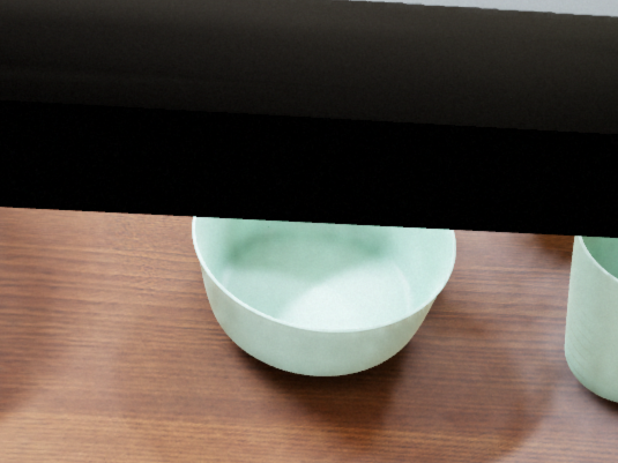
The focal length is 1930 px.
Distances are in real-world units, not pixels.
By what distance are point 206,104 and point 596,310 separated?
1.501ft

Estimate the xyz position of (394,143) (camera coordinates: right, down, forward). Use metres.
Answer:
(0.018, -0.019, 0.412)

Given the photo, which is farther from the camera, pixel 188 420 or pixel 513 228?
pixel 188 420

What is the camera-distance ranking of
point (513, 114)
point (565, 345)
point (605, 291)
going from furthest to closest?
point (565, 345)
point (605, 291)
point (513, 114)

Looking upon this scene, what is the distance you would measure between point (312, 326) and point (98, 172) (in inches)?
18.83

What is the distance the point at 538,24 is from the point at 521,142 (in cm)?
3.7

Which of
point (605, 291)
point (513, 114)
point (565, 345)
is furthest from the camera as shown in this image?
point (565, 345)

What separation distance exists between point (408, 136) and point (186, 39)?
53 millimetres

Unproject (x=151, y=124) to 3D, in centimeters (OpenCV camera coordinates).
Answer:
(-3.3, -2.3, 40.6)

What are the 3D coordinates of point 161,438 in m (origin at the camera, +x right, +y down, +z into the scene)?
(-0.064, 0.090, 0.838)

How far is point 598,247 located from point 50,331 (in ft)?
0.83

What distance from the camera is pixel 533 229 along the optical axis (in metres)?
0.43

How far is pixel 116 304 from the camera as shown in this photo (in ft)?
2.92

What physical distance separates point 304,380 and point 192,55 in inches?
18.33

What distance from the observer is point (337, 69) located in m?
0.42

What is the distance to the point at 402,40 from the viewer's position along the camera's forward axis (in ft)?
1.40

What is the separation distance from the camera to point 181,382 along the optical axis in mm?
862

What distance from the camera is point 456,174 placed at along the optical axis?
419 millimetres

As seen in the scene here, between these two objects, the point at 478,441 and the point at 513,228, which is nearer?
the point at 513,228

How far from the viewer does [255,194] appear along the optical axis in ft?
1.38

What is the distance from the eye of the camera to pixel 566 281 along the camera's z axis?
0.93 metres

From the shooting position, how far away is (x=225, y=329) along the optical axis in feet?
2.85

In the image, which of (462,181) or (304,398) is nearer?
(462,181)
